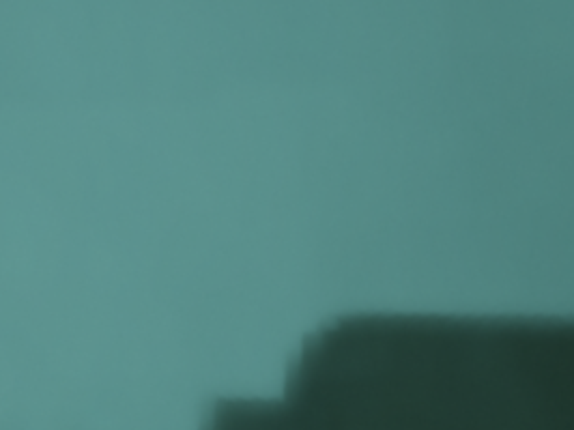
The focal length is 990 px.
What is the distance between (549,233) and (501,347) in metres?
0.010

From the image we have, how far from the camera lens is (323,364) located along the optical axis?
85mm

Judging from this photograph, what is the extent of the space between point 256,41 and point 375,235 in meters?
0.018

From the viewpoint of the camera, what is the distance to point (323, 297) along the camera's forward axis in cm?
8.3

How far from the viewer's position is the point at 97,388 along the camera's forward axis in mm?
81

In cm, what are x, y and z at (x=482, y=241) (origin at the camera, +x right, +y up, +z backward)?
(1.5, -0.2, -8.5)

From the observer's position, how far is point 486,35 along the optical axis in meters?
0.080

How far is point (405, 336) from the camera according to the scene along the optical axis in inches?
3.38

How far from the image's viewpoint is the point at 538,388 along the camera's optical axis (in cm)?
9.0

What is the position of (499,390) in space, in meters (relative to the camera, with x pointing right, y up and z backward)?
(0.018, -0.015, -0.089)

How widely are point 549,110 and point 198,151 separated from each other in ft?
0.089

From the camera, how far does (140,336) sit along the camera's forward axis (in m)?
0.081

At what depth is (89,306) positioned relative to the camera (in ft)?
0.260

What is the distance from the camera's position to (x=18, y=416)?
8.1 cm

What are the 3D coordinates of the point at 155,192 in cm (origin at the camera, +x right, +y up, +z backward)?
(-1.0, 0.2, -7.8)
